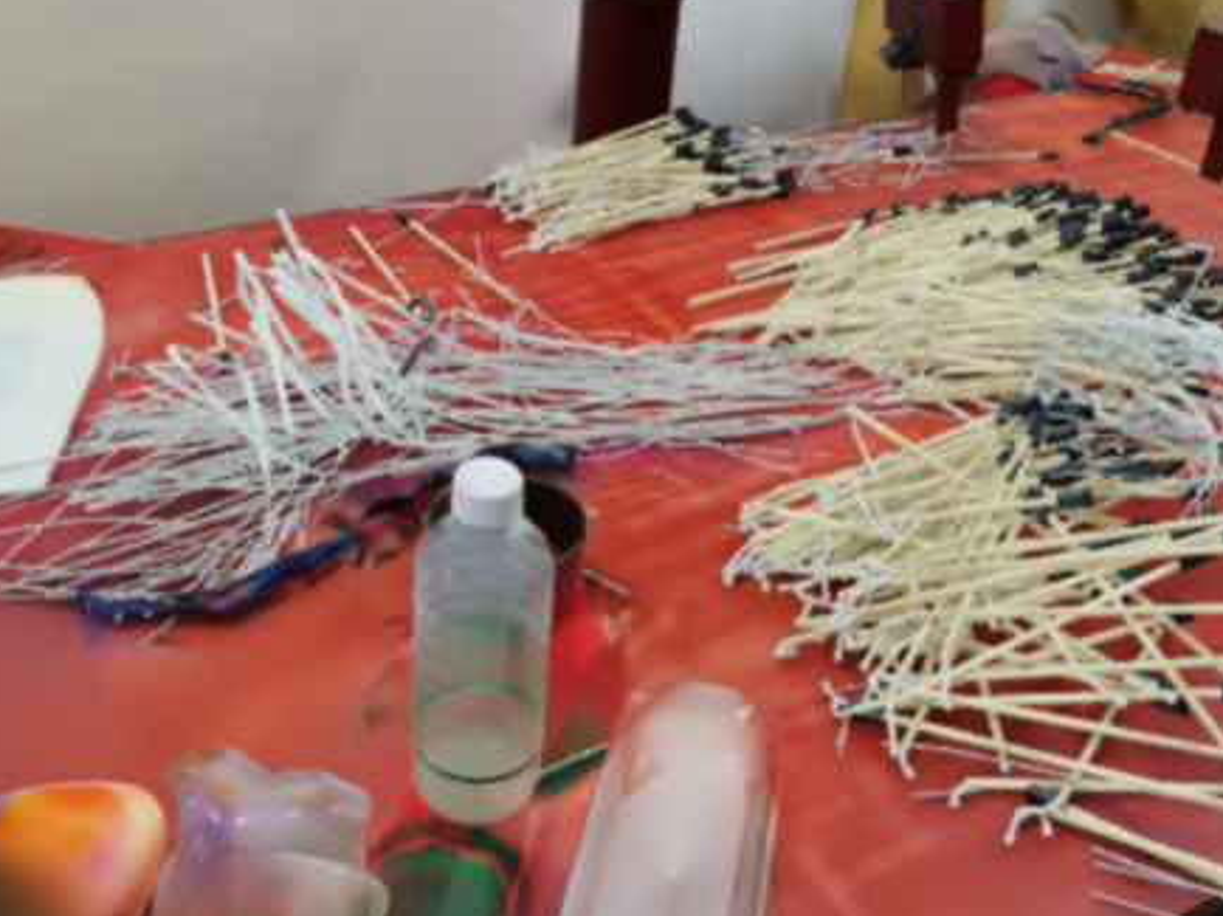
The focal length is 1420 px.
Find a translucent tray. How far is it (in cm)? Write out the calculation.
Pixel: (680, 892)
Endpoints: (575, 860), (763, 907)
Size in pixels = √((763 − 575)² + (907 − 860)²) = 194 px
Real size ≈ 9.1 cm
Depth = focal length × real size / size in pixels = 1420 × 9.1 / 194 = 66.6 cm
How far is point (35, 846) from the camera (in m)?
0.600
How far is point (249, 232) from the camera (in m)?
1.286
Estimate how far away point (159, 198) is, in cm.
199.1
